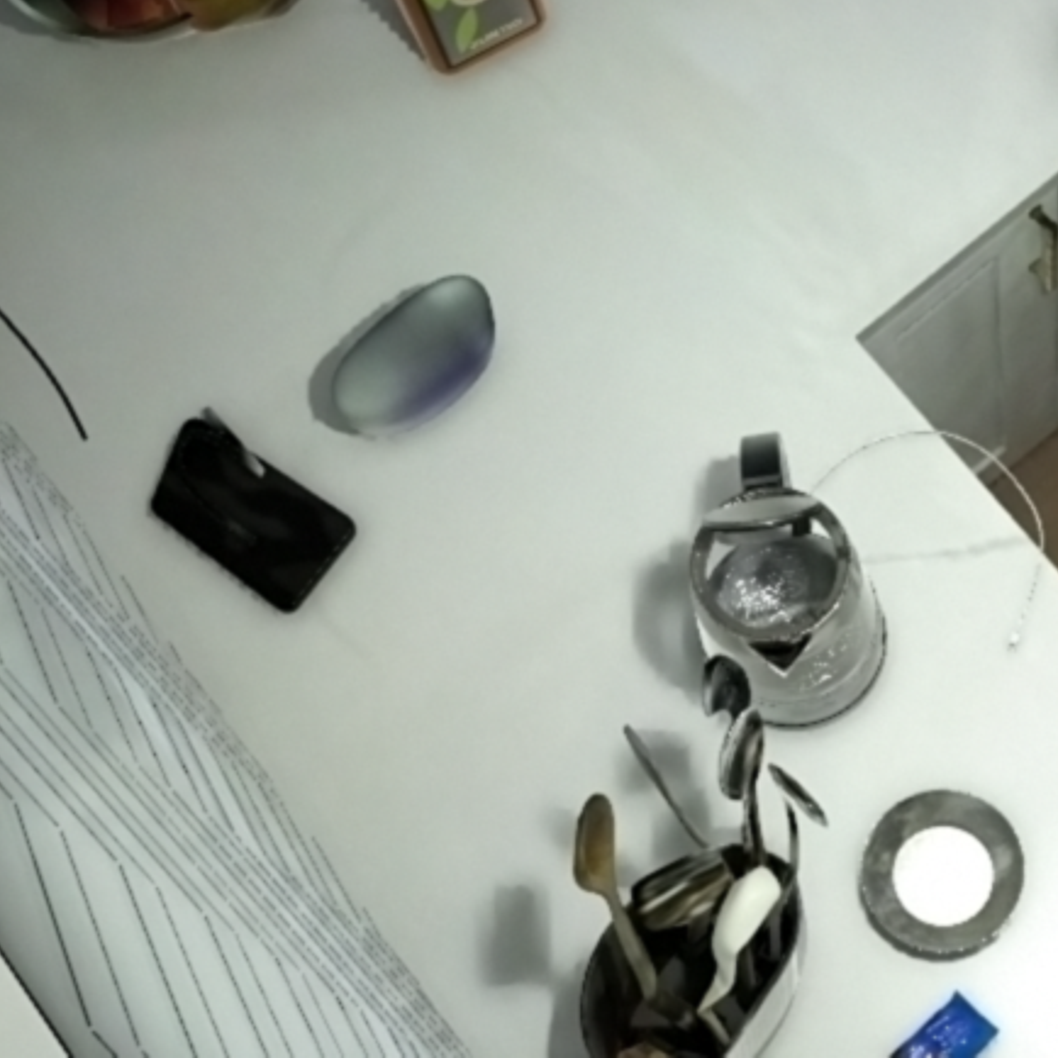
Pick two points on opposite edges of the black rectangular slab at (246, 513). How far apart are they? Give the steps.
Real size ≈ 9.6 cm
Endpoints: (212, 558), (280, 470)
Apparent size = √((280 − 212)² + (558 − 470)²) = 111 px
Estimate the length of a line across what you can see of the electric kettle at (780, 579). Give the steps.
Real size ≈ 13.8 cm
Endpoints: (697, 619), (853, 546)
Apparent size = √((853 − 697)² + (619 − 546)²) = 172 px
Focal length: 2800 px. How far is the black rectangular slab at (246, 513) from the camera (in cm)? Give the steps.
Depth = focal length × real size / apparent size = 2800 × 9.6 / 111 = 242.2 cm
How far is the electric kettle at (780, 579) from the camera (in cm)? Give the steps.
Depth = focal length × real size / apparent size = 2800 × 13.8 / 172 = 224.7 cm
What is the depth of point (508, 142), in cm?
258.6
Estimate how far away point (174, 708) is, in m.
2.097
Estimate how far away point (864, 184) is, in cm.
254.5
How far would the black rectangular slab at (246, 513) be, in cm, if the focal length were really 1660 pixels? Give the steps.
Depth = focal length × real size / apparent size = 1660 × 9.6 / 111 = 143.6 cm
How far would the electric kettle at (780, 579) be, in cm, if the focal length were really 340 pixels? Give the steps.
Depth = focal length × real size / apparent size = 340 × 13.8 / 172 = 27.3 cm
